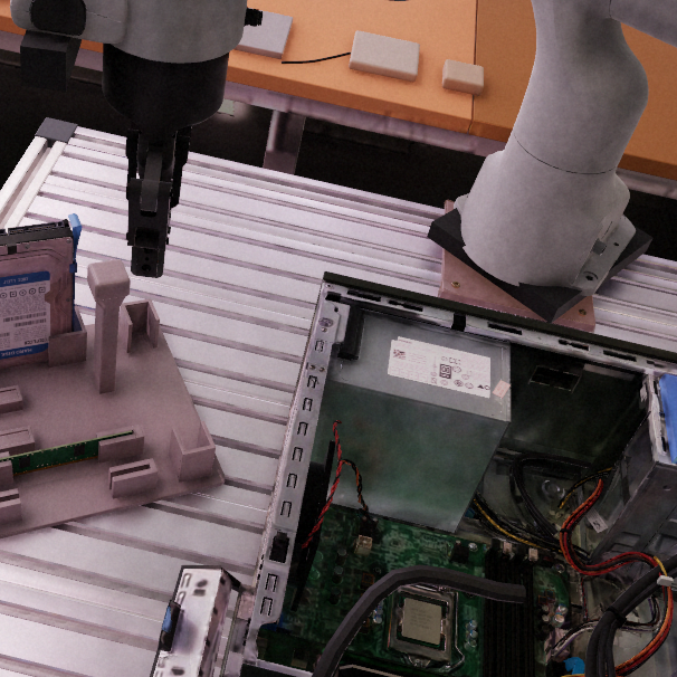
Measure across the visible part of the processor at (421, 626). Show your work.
Physical size: about 3.3 cm
Edge pixels: (417, 644), (427, 603)
Size in the image = sqrt((427 - 417)^2 + (644 - 603)^2) = 42 px
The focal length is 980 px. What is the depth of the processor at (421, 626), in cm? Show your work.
Distance from the camera = focal length * physical size / size in the image = 980 * 3.3 / 42 = 77.0 cm
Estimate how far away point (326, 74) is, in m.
1.438
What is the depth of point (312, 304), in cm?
102.0
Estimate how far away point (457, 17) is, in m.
1.632
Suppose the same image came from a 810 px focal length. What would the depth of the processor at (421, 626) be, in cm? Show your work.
Distance from the camera = focal length * physical size / size in the image = 810 * 3.3 / 42 = 63.6 cm
